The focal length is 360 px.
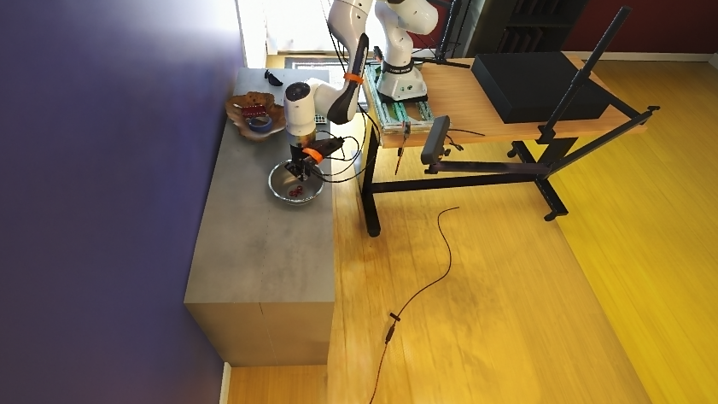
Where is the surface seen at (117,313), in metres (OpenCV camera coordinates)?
(-0.455, 0.210, 0.671)

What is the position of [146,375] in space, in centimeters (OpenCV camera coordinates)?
(-47.2, 38.3, 80.0)

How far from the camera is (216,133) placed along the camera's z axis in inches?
55.81

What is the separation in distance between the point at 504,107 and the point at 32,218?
1.63 m

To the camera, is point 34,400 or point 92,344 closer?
point 34,400

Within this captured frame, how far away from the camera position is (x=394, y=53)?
1.44 metres

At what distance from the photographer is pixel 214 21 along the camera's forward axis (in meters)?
1.38

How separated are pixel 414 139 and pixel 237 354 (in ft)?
3.75

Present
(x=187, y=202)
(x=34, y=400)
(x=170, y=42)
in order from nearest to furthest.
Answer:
(x=34, y=400)
(x=170, y=42)
(x=187, y=202)

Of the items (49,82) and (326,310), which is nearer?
(49,82)

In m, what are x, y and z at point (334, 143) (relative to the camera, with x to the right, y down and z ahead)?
(-0.077, -0.177, 1.093)

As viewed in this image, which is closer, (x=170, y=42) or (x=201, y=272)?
(x=170, y=42)

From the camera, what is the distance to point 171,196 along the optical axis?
937 mm

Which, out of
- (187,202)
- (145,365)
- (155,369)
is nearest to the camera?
(145,365)

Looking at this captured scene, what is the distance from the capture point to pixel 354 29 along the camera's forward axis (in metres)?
0.98

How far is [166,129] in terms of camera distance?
0.90m

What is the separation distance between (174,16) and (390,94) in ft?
2.93

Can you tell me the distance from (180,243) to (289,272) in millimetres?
330

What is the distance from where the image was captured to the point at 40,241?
1.536 feet

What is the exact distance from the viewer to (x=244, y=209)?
1253 mm

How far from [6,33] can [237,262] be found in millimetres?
828

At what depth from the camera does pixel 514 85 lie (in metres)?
1.65

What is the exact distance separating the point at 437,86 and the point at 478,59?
24.9 cm
